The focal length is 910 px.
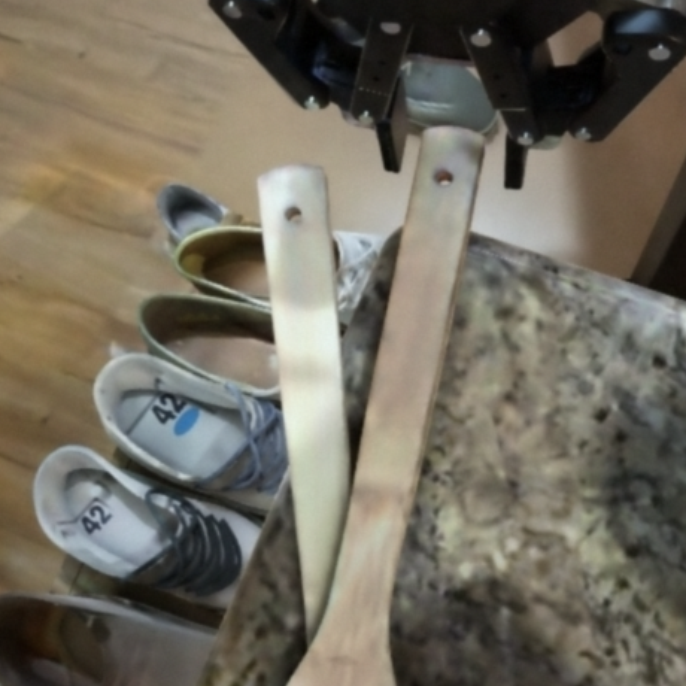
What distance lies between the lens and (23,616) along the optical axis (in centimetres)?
66.1

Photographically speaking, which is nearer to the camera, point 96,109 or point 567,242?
point 567,242

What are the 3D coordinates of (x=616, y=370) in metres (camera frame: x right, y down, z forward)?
(0.099, 0.010, 0.324)

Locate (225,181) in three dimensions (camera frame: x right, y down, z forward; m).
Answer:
(-0.170, -0.235, 1.339)

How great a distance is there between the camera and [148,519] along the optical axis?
73.2cm

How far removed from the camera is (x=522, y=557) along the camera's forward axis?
0.310 meters

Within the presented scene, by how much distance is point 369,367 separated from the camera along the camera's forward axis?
13.31 inches

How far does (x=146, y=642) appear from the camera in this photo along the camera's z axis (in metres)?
0.610

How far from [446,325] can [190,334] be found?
475mm

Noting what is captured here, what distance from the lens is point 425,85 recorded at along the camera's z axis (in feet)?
4.172

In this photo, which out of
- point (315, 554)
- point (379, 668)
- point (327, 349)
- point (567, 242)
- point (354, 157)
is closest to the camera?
point (379, 668)

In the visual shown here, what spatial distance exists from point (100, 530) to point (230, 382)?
161mm

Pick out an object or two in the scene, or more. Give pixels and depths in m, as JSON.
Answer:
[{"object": "white trainer", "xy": [91, 492], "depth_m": 0.745}, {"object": "wooden utensil", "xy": [304, 346], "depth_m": 0.335}, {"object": "brown shoe", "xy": [154, 671], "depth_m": 0.590}]

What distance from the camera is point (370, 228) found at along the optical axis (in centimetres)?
128.5

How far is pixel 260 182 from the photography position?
1.160 feet

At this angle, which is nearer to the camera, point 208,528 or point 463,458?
point 463,458

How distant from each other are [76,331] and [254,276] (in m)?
0.608

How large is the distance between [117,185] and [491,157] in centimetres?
54.9
